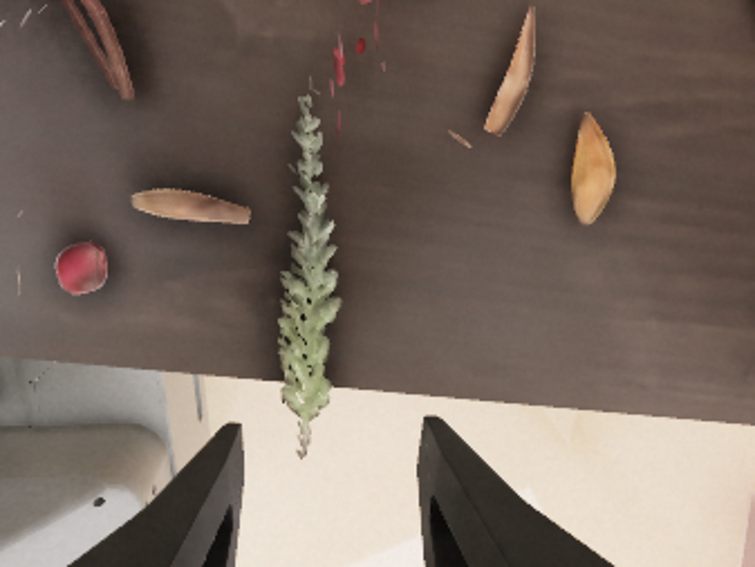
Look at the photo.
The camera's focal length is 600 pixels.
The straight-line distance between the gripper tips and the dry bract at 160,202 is 75 mm.
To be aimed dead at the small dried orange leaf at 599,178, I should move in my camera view up.
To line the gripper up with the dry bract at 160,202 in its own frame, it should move 42 mm left and 29 mm up.
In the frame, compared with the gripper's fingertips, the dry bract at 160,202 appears higher.
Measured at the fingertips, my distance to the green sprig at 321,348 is 50 mm.
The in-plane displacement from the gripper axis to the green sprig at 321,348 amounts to 3 mm left and 11 mm down.
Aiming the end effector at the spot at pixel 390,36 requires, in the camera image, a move up.
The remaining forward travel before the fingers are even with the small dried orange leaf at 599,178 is 59 mm.
